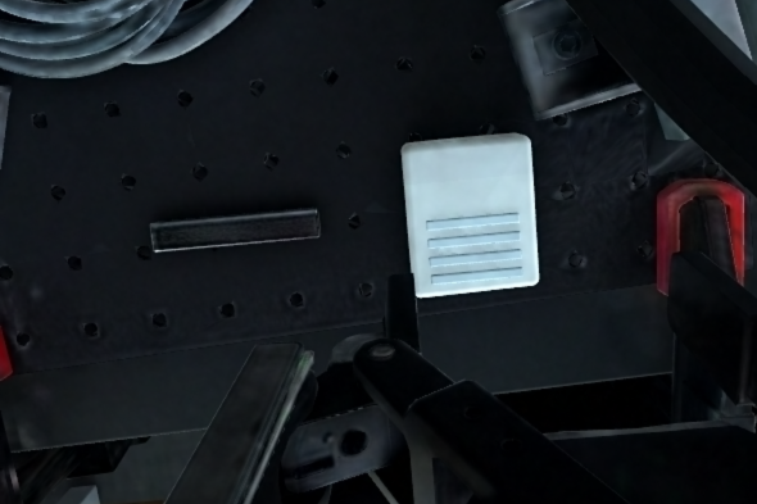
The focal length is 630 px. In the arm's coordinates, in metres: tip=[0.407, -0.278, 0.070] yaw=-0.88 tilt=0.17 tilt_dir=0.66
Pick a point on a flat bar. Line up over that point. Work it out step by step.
Flat bar: at (276, 230)
Where the gripper would land: (517, 258)
Gap right in the image ≈ -0.081 m
Gap up in the image ≈ 0.012 m
Image right, in the arm's axes = (cos(yaw), sin(yaw)) = (cos(-0.88), sin(-0.88)) = (0.637, -0.771)
Image up, in the arm's axes = (-sin(yaw), cos(yaw)) = (0.771, 0.637)
Move = gap right × image right + gap up × image up = -0.081 × (0.637, -0.771) + 0.012 × (0.771, 0.637) = (-0.042, 0.070) m
New position = tip + move = (0.407, -0.278) + (-0.042, 0.070) = (0.365, -0.208) m
Distance to move = √((-0.042)² + 0.070²) = 0.082 m
Lined up already (within 0.02 m)? 0.082 ≥ 0.02, so no
